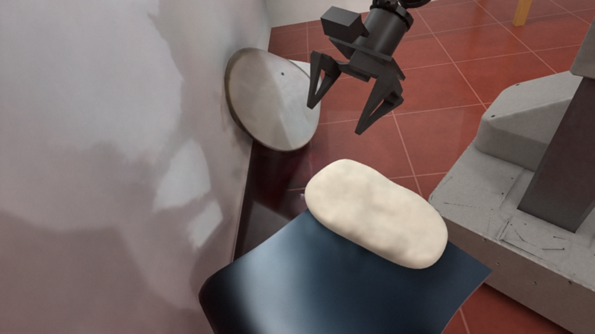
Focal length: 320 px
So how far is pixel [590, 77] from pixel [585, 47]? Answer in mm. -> 53 millimetres
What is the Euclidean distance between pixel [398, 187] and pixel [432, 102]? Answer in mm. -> 1027 millimetres
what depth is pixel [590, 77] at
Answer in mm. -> 540 millimetres
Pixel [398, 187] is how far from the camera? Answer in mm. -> 717 millimetres
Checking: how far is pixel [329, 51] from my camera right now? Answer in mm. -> 2137 millimetres
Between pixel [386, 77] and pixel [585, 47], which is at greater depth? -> pixel [585, 47]
